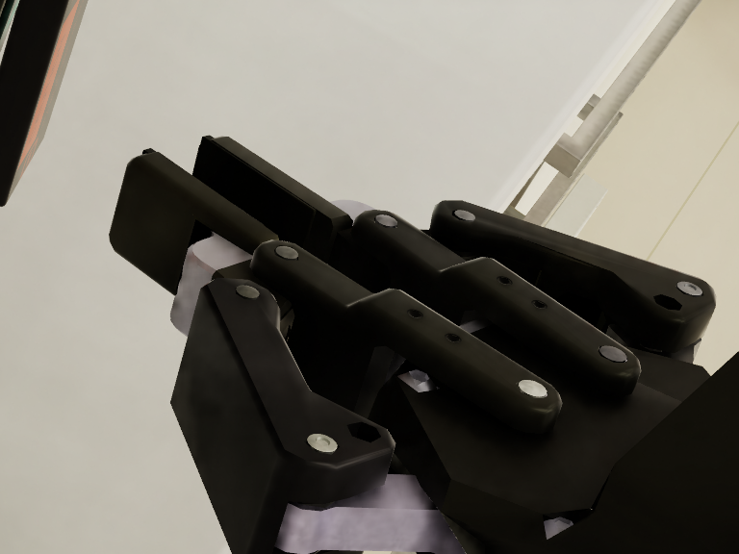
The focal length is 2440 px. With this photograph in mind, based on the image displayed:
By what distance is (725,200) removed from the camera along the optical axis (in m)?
2.240

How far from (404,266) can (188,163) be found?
1.269 ft

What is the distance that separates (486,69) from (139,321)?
0.204 metres

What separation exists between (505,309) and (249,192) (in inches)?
2.54

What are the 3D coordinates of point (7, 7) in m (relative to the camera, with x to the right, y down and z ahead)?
(-0.050, -0.037, 0.337)

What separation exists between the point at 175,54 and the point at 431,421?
472 millimetres

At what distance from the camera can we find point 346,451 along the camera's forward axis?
0.403 m

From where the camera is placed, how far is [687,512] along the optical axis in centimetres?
39.7

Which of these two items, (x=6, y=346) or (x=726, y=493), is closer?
(x=726, y=493)

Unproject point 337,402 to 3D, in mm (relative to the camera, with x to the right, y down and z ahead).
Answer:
(-6, 23, 450)

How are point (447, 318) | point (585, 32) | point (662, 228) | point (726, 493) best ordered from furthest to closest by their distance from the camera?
point (662, 228) > point (585, 32) > point (447, 318) > point (726, 493)

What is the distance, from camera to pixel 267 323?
0.433 m

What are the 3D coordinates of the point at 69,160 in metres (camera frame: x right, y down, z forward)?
(-0.102, -0.040, 0.830)

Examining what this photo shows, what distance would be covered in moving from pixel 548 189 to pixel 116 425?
57.2 cm

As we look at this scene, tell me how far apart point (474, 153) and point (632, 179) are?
1325mm

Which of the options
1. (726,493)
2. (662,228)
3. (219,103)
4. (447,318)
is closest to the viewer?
(726,493)

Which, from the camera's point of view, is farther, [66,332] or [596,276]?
[66,332]

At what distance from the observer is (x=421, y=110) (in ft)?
2.975

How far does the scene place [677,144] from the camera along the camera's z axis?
2263mm

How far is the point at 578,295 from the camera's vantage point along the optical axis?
0.489 metres

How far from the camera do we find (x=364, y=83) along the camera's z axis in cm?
90.4

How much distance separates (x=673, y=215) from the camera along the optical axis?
220.2 centimetres

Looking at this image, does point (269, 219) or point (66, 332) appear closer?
point (269, 219)
